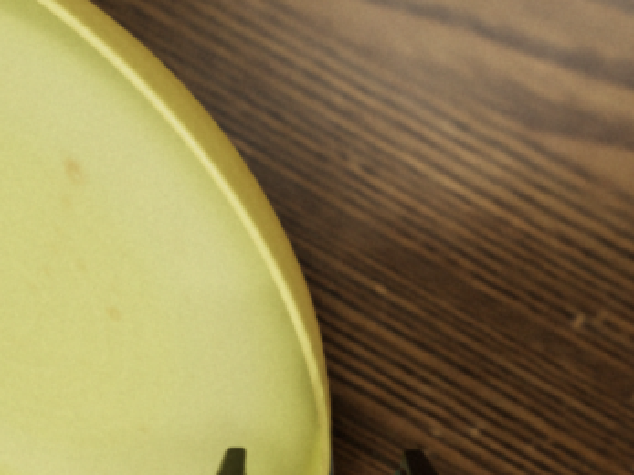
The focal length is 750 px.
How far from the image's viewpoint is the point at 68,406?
0.631 feet

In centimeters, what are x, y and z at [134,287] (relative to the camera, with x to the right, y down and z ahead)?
(-4.0, 1.1, 16.1)

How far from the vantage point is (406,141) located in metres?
0.16

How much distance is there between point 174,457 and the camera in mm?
186

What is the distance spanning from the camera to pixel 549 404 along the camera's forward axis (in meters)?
0.17

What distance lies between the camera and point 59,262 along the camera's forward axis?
0.17m

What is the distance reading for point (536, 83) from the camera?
0.15 m

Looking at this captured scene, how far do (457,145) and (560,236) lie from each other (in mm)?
28

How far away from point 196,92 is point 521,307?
0.277 feet

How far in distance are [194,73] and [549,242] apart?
0.08m

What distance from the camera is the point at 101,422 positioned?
19.0 centimetres

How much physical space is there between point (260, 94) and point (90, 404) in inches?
3.57

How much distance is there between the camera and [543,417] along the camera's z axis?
171mm

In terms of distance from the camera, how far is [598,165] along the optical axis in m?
0.15

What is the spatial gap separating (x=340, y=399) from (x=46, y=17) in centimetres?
10.8

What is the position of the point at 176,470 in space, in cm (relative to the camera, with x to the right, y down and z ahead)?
(-3.6, 6.0, 18.9)

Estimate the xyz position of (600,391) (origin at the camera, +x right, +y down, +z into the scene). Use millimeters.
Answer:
(62, 34, 165)
